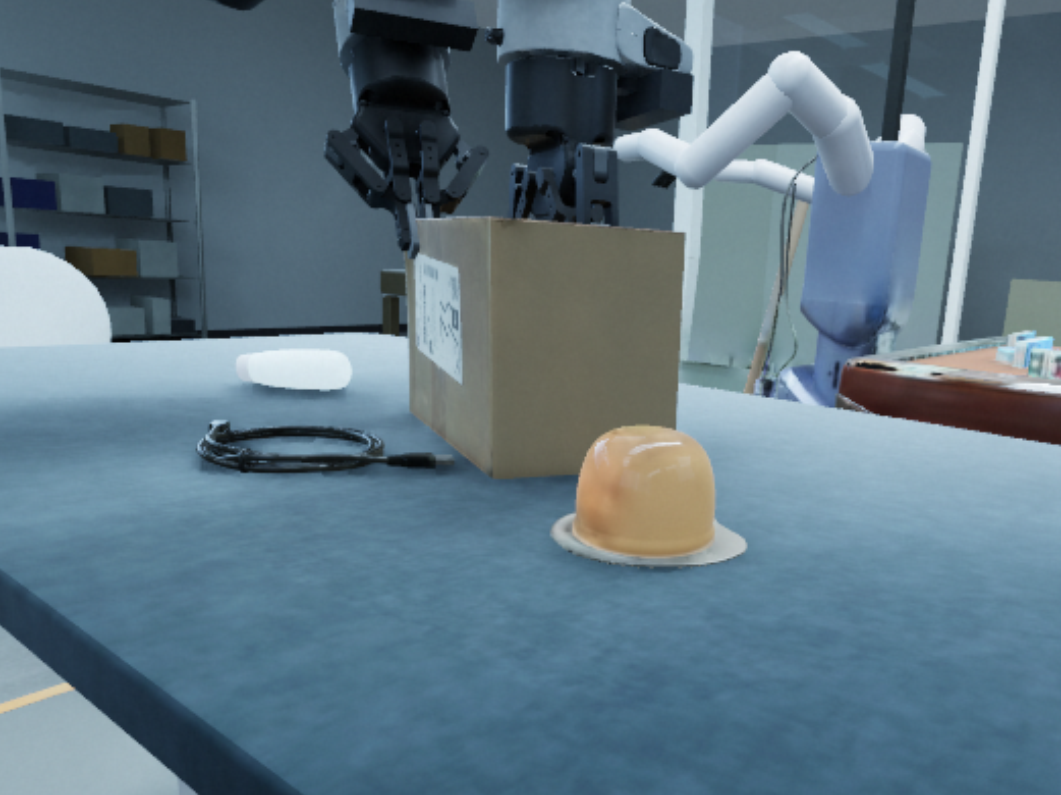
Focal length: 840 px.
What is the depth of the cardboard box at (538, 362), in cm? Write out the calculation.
True size ≈ 15.7 cm
Endpoints: (533, 476), (546, 220)
Size in pixels = √((546 - 533)² + (476 - 220)²) = 256 px
Distance = focal length · true size / size in pixels = 840 · 15.7 / 256 = 51.5 cm
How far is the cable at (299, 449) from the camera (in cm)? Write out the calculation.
True size ≈ 16.0 cm
Endpoints: (197, 444), (453, 458)
Size in pixels = √((453 - 197)² + (458 - 444)²) = 256 px
Distance = focal length · true size / size in pixels = 840 · 16.0 / 256 = 52.5 cm
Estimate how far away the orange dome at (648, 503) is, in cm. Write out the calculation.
True size ≈ 7.2 cm
Endpoints: (648, 426), (648, 566)
Size in pixels = 566 - 426 = 140 px
Distance = focal length · true size / size in pixels = 840 · 7.2 / 140 = 43.2 cm
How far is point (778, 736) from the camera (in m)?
0.258
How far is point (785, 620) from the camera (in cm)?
34.3
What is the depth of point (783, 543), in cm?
43.8
